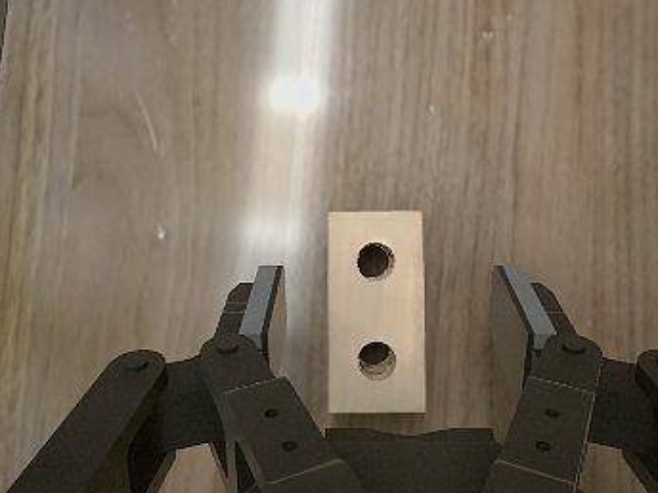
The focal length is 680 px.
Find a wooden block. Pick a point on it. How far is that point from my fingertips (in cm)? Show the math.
Where the fingertips would meet: at (388, 298), depth ≈ 19.0 cm
Wooden block: at (400, 379), depth ≈ 20.4 cm
Ahead = object depth − fingertip depth = 20.4 − 19.0 = 1.4 cm
Right of the fingertips ≈ 0.4 cm
Down from the fingertips ≈ 2.6 cm
Total distance = √(ahead² + right² + down²) = √(1.4² + 0.4² + 2.6²) = 3.0 cm
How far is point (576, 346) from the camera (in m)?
0.145
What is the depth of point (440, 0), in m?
0.247
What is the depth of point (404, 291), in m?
0.207
